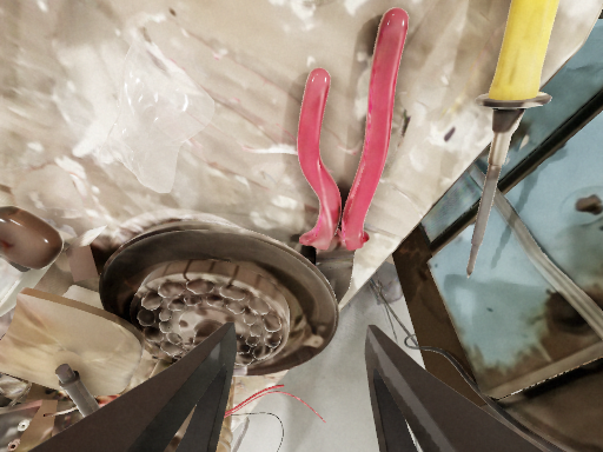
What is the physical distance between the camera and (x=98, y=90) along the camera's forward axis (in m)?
0.172

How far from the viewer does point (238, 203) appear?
217mm

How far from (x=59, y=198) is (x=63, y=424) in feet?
0.990

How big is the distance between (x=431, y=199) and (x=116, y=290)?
0.857 feet

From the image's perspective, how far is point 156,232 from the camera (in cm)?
19.6

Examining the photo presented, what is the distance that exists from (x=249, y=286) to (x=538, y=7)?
0.692 ft

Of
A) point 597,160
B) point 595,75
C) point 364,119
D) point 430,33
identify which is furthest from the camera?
point 595,75

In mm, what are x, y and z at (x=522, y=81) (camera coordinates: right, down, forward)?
(106, -70, 141)

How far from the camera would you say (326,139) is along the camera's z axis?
187 mm

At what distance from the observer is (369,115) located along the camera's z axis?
16.6 centimetres

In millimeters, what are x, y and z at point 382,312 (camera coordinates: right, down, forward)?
(287, 308, 1044)

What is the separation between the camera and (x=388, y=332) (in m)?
0.981

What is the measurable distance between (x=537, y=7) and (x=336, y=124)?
0.102m

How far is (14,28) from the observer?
0.155 metres

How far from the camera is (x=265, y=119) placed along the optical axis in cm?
18.0

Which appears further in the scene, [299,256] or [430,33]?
[299,256]

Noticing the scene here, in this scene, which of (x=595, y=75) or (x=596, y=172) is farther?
(x=595, y=75)
